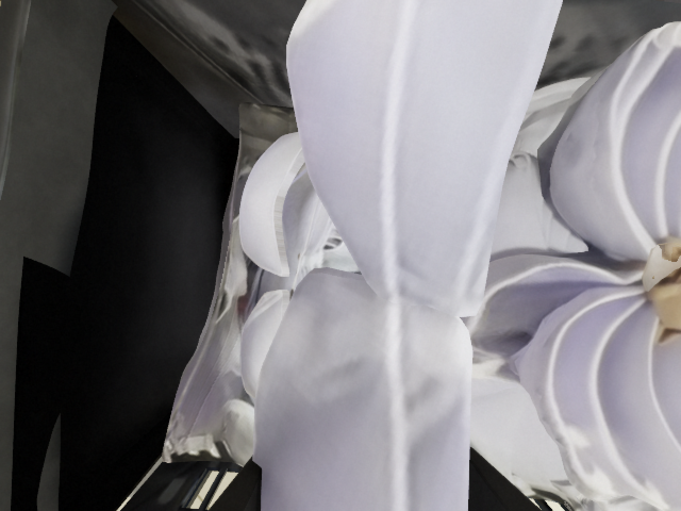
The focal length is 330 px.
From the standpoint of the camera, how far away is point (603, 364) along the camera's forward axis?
0.163 meters

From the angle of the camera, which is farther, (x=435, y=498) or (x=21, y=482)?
(x=21, y=482)

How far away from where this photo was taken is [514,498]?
0.062 m

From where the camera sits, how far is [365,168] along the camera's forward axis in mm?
68

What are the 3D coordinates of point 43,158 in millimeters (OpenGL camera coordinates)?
(-153, 50, -172)

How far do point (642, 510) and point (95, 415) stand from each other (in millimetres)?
347

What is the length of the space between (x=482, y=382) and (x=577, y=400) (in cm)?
5.0

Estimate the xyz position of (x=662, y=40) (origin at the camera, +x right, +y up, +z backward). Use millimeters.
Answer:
(143, 95, -148)

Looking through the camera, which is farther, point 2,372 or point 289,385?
point 2,372

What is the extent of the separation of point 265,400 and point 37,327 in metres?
0.175

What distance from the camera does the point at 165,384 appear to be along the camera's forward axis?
12.15 inches

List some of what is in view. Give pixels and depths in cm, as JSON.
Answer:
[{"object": "white curved fabric", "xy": [270, 257], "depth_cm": 24.3}]

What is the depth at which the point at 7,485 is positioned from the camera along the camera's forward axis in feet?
0.543

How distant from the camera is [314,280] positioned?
7.6 centimetres

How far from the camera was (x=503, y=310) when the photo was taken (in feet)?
0.613

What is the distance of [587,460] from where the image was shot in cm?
14.3

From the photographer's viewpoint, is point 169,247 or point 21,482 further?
point 169,247

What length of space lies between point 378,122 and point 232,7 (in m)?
0.189
